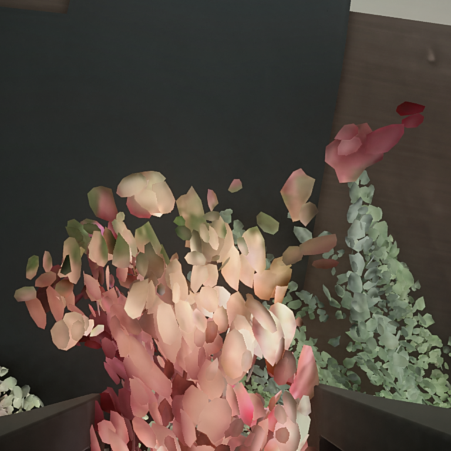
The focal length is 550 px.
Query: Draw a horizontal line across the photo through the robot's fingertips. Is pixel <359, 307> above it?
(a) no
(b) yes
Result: b
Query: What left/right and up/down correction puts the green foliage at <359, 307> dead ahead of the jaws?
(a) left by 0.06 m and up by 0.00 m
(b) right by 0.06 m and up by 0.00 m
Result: b
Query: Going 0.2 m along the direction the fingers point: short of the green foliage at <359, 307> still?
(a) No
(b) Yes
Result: a
